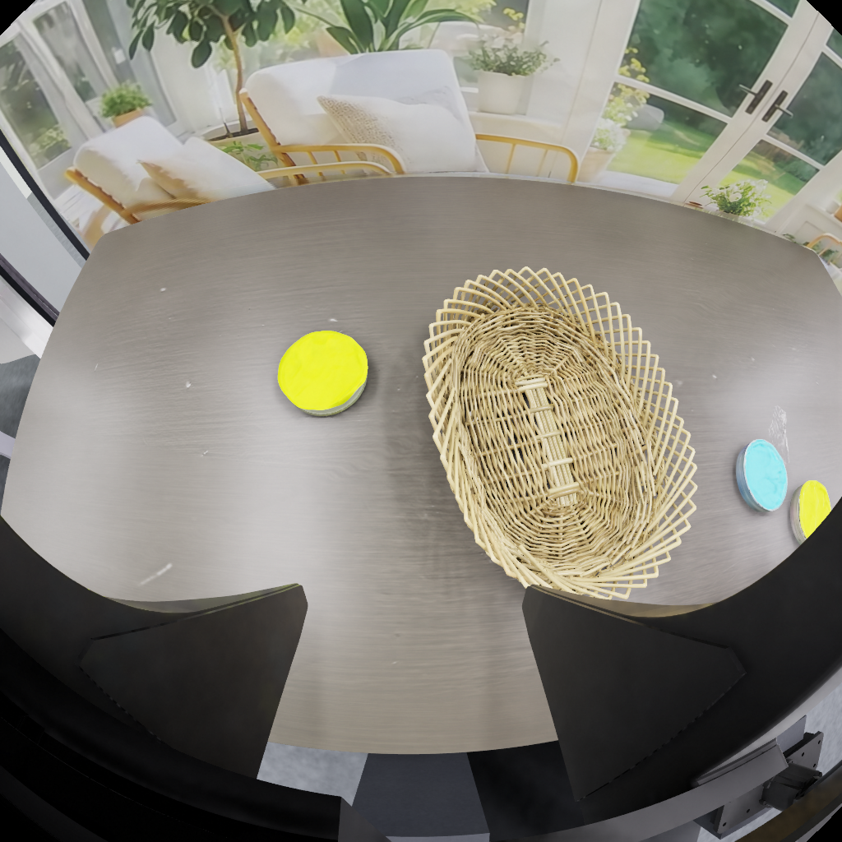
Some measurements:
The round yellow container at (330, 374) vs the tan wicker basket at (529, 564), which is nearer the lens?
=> The tan wicker basket
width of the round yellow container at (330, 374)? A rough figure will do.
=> ~3 inches
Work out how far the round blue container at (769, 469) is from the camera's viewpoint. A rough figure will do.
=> ~13 inches
